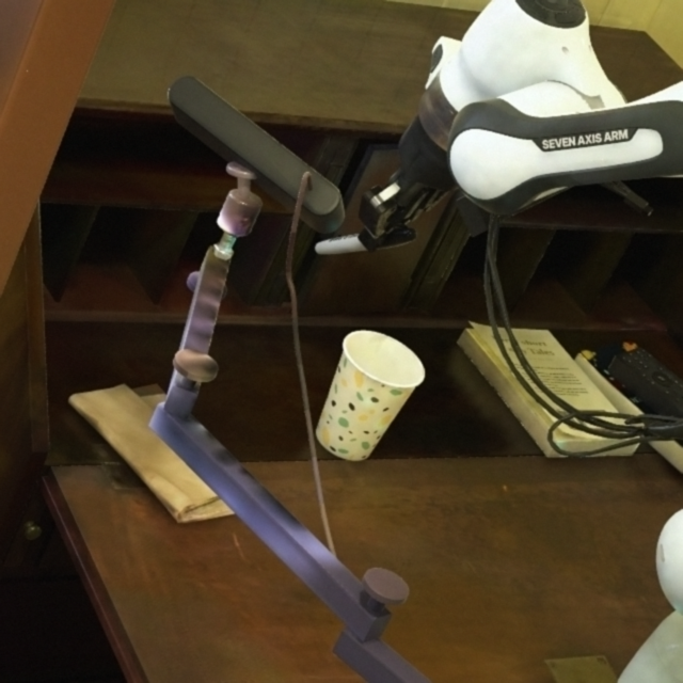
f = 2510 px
Can you tell how far the white speckled cup at pixel <381, 369> is from the camera?
Answer: around 256 cm
Which is closest to the camera between point <505, 88> and point <18, 86>?
Answer: point <18, 86>
Does point <543, 295> appear closer to the camera than the marker pen at pixel <349, 241> in this picture?
Answer: no
Kindly provide the distance between point <303, 114> and the marker pen at pixel <349, 241>.
Answer: around 16 cm
How far does point <255, 642> sit from the white speckled cup at pixel <381, 369>?
Answer: around 38 cm
Of the two, point <649, 333> and point <292, 442>, which one is farther back?
Answer: point <649, 333>
How far does the camera sit from point <255, 642>?
Answer: around 229 cm
Distance of point <303, 114> from the lens?
Answer: around 255 cm
